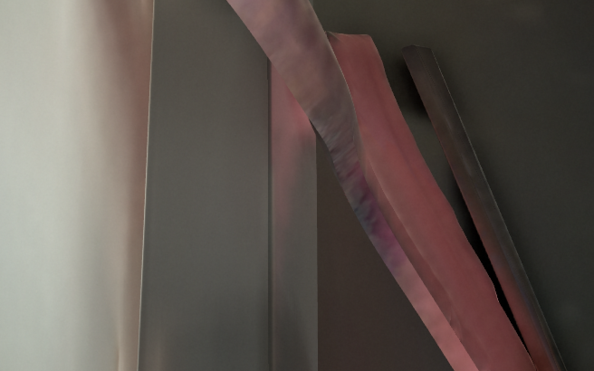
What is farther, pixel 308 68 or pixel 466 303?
pixel 466 303

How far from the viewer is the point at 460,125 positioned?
0.343 metres

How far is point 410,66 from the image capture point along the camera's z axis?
35.0cm

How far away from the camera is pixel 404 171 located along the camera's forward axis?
0.318 metres

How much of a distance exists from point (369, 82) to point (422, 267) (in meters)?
0.070

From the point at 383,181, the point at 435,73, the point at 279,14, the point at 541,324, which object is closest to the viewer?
the point at 279,14

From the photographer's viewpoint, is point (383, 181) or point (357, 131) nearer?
point (357, 131)

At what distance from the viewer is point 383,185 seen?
11.04 inches

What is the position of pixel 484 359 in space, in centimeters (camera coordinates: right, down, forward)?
(3.8, 3.5, 28.0)

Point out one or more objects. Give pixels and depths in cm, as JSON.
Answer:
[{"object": "pink squeegee", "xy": [416, 237], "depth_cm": 28.7}]

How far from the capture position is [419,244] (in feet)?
0.934

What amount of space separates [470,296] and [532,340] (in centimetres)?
2.1

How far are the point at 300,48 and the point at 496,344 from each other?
0.392 feet

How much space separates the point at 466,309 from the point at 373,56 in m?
0.079

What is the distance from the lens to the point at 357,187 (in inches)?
9.98

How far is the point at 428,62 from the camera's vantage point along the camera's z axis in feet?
1.154

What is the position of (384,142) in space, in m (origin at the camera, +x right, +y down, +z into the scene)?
(0.020, -0.010, 0.317)

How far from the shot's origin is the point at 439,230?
0.313 m
